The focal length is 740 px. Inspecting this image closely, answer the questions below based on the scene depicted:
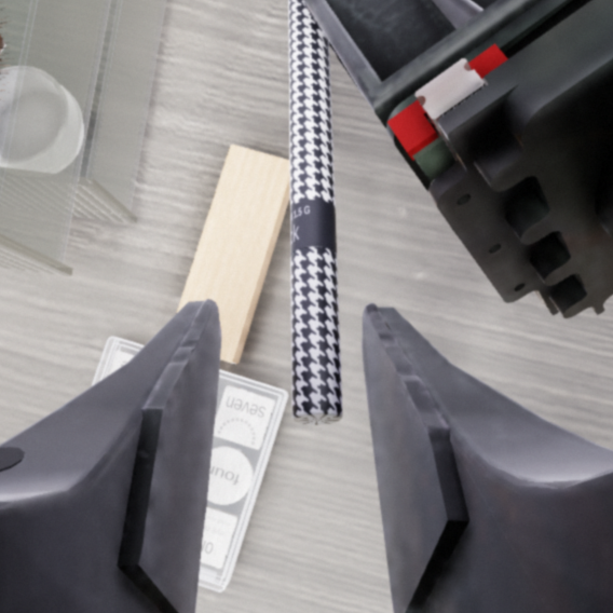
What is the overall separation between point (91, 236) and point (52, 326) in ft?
0.118

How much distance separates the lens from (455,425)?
0.089 meters

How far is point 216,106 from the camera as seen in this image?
0.927ft

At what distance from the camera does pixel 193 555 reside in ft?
0.404

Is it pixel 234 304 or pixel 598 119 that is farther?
pixel 234 304

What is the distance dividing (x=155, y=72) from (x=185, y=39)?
0.057ft

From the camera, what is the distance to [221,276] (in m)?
0.259

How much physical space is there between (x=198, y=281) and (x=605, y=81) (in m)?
0.178

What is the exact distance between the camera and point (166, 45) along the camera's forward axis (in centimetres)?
28.6

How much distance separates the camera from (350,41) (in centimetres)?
13.8

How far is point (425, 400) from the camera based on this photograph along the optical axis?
3.88 inches

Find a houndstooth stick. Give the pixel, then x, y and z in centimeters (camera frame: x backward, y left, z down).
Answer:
(314, 179), at (-15.8, -0.2, -2.7)

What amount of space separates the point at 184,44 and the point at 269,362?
0.126 m

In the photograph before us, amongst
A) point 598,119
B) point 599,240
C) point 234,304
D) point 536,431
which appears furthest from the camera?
point 234,304

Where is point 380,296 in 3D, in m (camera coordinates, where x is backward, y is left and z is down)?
(-0.271, -0.027, -0.004)

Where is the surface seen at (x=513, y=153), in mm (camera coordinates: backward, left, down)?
(-109, -30, -22)

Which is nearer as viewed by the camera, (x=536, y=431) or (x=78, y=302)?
(x=536, y=431)

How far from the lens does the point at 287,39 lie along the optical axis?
28.5 centimetres
